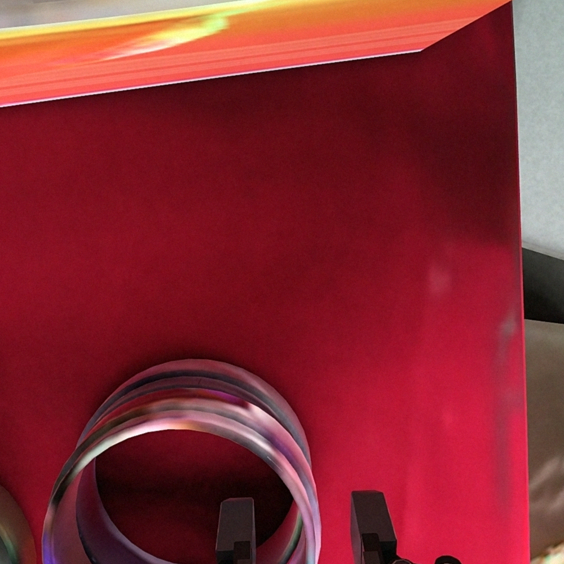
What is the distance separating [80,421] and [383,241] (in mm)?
111

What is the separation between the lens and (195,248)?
0.205 m

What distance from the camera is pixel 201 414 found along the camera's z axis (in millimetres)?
171

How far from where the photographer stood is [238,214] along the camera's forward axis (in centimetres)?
20.4

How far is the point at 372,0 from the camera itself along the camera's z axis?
113mm

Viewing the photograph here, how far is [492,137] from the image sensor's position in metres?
0.202

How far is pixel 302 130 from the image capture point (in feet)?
0.658

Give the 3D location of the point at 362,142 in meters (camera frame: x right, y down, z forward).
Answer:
(0.024, -0.042, 0.201)

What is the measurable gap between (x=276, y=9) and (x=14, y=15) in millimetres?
40

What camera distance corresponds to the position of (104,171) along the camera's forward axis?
20.1 cm

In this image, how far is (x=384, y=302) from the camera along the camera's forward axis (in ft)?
0.682

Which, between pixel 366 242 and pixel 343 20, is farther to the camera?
pixel 366 242

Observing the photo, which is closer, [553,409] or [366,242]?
[366,242]

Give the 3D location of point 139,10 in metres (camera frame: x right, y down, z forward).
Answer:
(-0.021, -0.041, 0.100)

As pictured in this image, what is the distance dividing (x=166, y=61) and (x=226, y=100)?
4.6cm

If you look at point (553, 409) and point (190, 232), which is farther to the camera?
point (553, 409)
